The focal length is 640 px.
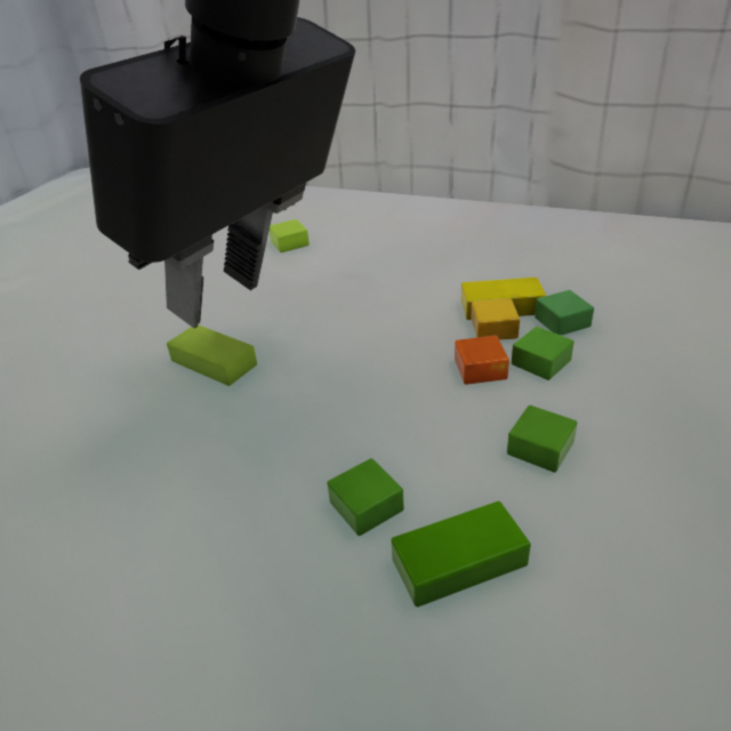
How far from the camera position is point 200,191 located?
0.957 feet

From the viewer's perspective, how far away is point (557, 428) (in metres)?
0.345

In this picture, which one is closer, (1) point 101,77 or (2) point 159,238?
(1) point 101,77

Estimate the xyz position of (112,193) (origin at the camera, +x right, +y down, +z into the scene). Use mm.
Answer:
(-111, -76, 279)

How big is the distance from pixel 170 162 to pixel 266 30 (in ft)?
0.225

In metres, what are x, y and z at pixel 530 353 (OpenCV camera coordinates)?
(0.105, -0.008, 0.403)

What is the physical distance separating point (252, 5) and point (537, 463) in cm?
25.7

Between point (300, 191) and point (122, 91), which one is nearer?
point (122, 91)

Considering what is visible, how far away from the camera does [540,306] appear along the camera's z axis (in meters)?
0.450

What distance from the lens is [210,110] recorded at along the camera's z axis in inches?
10.39

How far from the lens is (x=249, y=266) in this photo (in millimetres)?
403

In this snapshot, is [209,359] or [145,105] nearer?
[145,105]

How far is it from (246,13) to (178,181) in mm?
73

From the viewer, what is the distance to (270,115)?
302mm

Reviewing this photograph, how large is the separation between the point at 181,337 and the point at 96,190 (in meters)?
0.169

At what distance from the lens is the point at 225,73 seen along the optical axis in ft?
0.913

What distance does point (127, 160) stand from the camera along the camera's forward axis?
26.0 centimetres
